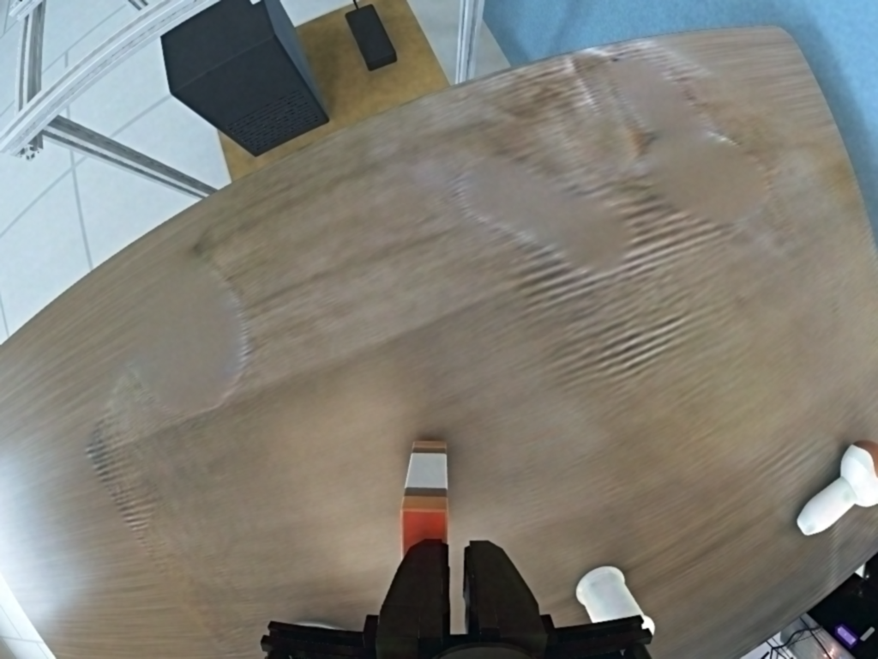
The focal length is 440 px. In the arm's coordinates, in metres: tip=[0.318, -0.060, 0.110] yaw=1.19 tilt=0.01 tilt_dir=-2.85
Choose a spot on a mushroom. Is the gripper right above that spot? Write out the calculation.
Mushroom: at (859, 462)
Spot straight below the gripper: (451, 479)
Error right in the image: about 0.265 m
Error up in the image: about -0.010 m (as if seen from straight overhead; perspective puts the point's pixel above the landing spot)
Image right, in the arm's axes = (cos(yaw), sin(yaw)) = (cos(1.19), sin(1.19)) = (0.372, 0.928)
Image up, in the arm's axes = (-sin(yaw), cos(yaw)) = (-0.928, 0.372)
Move = error right * image right + error up * image up = 0.265 * (0.372, 0.928) + (-0.010) * (-0.928, 0.372) = (0.108, 0.242) m
New position = tip + move = (0.318, -0.060) + (0.108, 0.242) = (0.426, 0.182) m
Length of the move = sqrt(0.108^2 + 0.242^2) = 0.265 m
Lined up (within 0.02 m)? 0.265 >= 0.02, so no
